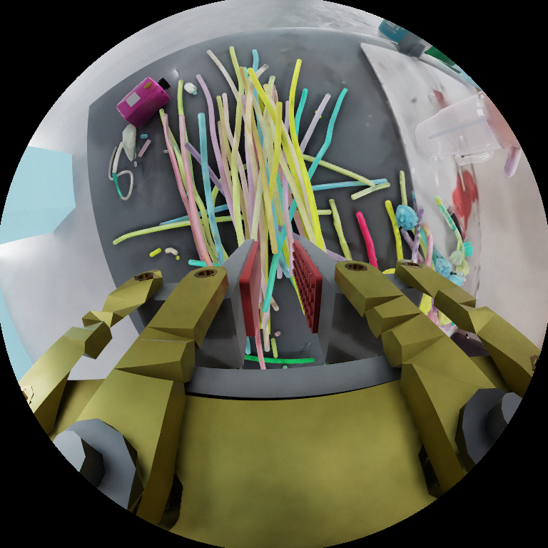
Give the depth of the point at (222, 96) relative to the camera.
around 16.3 cm
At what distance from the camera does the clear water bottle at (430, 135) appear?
around 14.8 cm
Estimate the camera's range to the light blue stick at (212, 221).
around 19.2 cm
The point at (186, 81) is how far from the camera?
around 15.2 cm
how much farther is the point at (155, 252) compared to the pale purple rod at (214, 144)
around 3.5 cm
